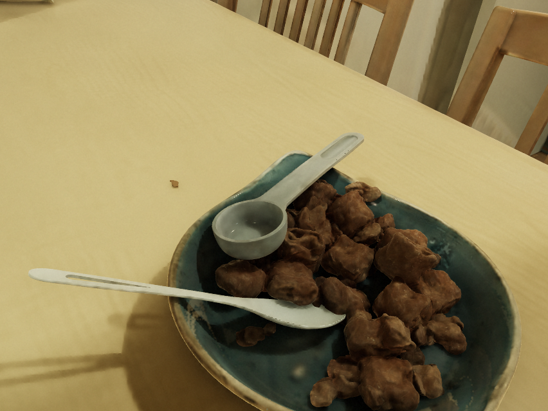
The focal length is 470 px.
Input: is the camera less than 0.5m away from the grey measuring spoon at 255,239
[A] No
[B] Yes
Output: B
Input: The spot at pixel 93,4 — depth?
[A] 1.648m
[B] 3.396m
[C] 0.800m
Output: C
Input: What depth would a depth sensor at the camera report for the wooden chair at 523,31?
[A] 2.801m
[B] 0.635m
[C] 1.334m
Output: B
Input: How much more distant from the viewpoint is the spot at pixel 206,25 than the white plastic spoon at 265,308?
[A] 1.120m
[B] 0.240m
[C] 0.111m
[D] 0.519m
Output: D
Input: Camera-to-spot at pixel 210,315 range?
[A] 0.063m
[B] 0.032m
[C] 0.248m
[D] 0.125m
Output: C
